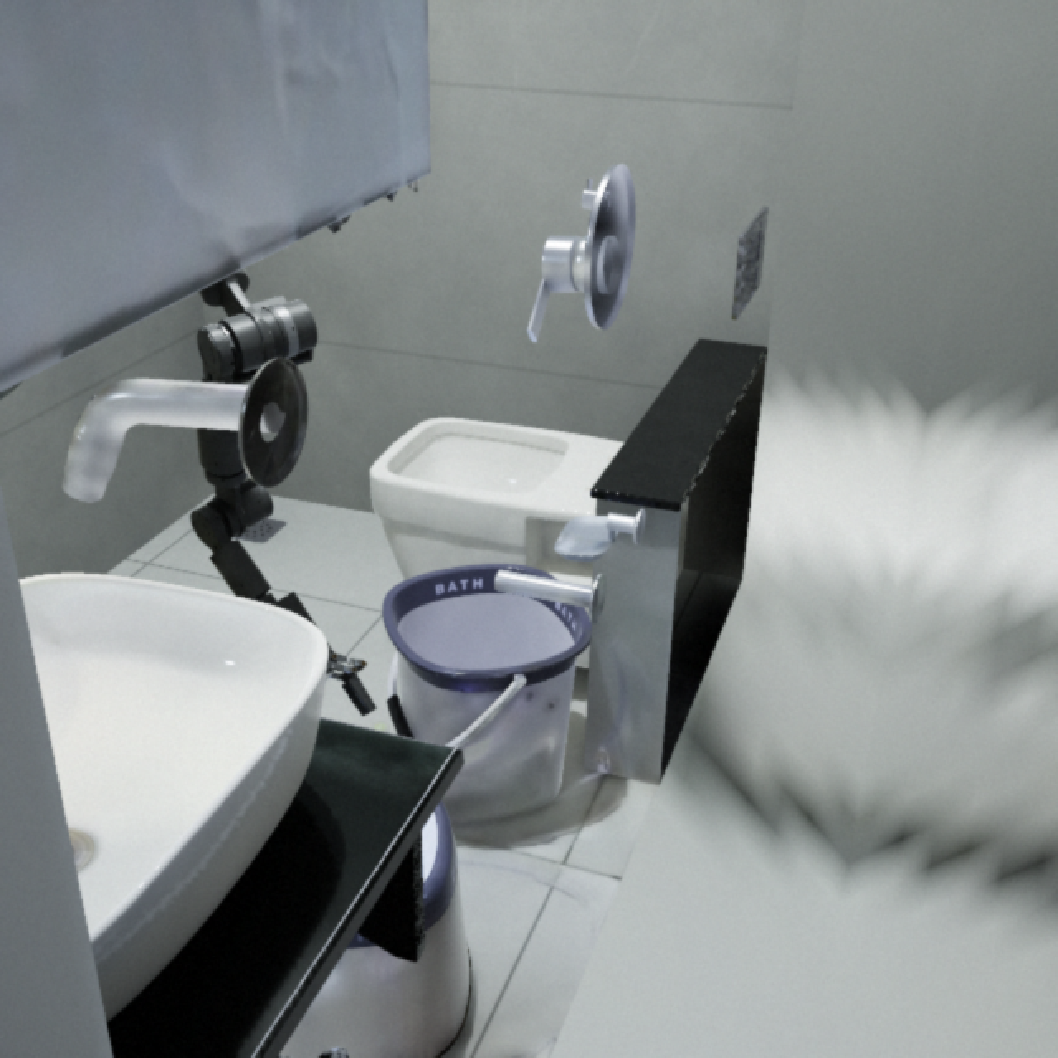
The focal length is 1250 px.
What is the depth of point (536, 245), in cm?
267.2
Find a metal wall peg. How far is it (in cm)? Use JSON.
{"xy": [541, 584], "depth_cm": 151.4}
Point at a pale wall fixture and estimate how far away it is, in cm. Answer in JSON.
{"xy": [599, 539], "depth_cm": 170.1}
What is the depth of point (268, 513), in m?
1.75
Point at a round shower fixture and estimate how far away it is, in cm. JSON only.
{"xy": [614, 204], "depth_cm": 130.8}
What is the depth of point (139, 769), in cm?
99.3
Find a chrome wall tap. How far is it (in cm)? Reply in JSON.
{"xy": [100, 452], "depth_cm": 72.0}
